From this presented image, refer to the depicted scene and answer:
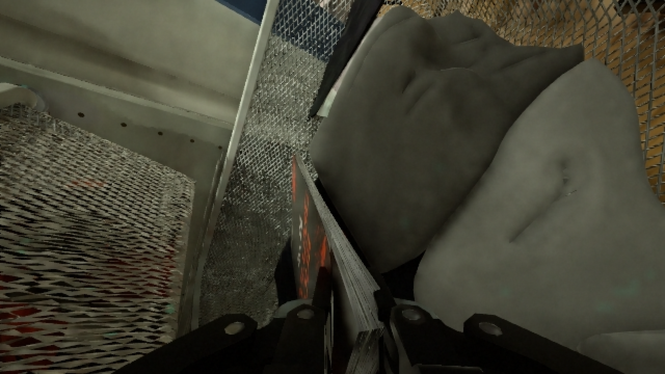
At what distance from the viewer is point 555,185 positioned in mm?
89

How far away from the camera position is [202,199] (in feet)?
1.06

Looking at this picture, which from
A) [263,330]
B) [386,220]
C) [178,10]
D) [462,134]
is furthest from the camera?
[178,10]

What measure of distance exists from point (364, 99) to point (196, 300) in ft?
1.25

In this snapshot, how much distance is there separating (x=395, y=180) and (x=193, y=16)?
27.0 centimetres

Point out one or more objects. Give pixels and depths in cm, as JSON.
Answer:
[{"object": "dark folded cloth", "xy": [360, 18], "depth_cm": 20.9}]

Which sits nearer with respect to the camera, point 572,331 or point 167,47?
point 572,331

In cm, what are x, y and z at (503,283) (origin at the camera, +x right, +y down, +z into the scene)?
(7.8, 4.4, 9.8)

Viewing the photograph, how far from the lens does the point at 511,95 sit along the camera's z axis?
0.12 meters

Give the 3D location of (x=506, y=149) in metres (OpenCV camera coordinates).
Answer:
(0.087, -0.019, 0.108)

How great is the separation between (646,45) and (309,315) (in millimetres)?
771

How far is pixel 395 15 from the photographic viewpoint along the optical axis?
0.14 metres

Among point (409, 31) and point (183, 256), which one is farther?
point (183, 256)

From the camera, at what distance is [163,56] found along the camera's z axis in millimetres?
235

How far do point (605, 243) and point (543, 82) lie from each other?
8.0cm

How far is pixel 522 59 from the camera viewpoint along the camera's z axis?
118 millimetres

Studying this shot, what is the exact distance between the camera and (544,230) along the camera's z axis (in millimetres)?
89

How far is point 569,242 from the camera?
83 mm
